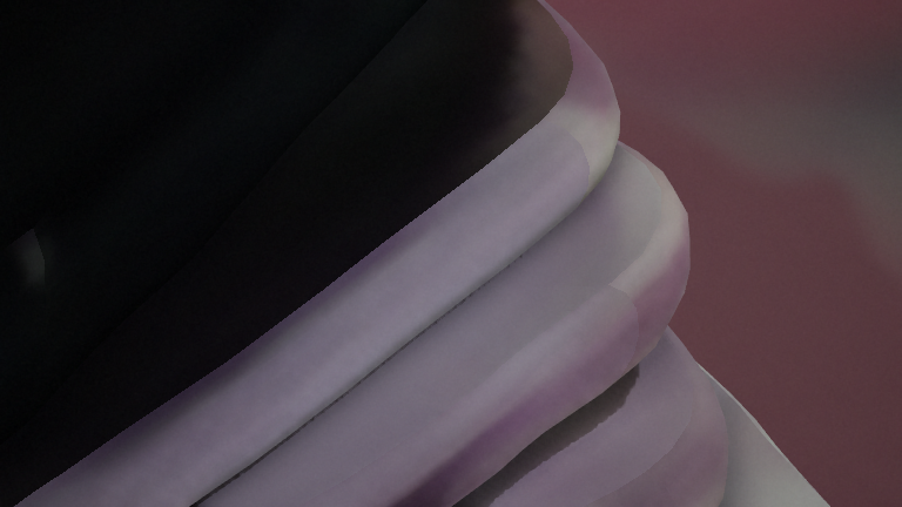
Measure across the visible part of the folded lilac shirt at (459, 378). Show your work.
Real size ≈ 2.6 cm
Edges: (420, 332), (521, 450)
Apparent size = sqrt((521 - 420)^2 + (450 - 332)^2) = 155 px
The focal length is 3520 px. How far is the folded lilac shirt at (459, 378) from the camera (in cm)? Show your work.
Distance = focal length * real size / apparent size = 3520 * 2.6 / 155 = 59.0 cm
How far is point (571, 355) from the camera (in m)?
0.585
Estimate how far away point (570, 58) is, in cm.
59.9
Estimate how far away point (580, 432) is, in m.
0.599
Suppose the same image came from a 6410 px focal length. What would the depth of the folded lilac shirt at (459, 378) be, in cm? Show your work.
Distance = focal length * real size / apparent size = 6410 * 2.6 / 155 = 107.5 cm
